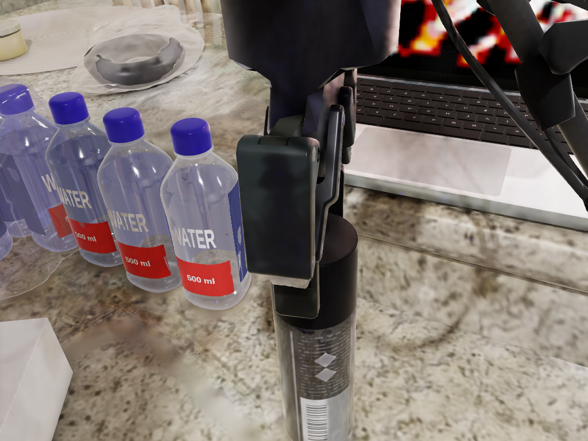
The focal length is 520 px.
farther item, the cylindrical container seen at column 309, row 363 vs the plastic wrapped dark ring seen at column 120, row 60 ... plastic wrapped dark ring
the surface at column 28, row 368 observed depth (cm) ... 35.9
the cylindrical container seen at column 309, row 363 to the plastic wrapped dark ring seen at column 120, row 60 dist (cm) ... 48.1
